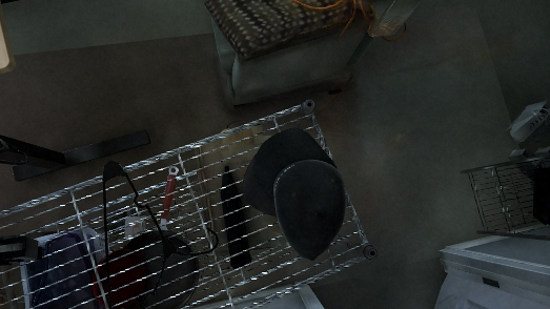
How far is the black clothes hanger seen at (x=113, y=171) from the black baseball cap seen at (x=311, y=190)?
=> 44.5 cm
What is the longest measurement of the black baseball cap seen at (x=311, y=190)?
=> 25.6 cm
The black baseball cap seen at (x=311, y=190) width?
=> 14.2 cm
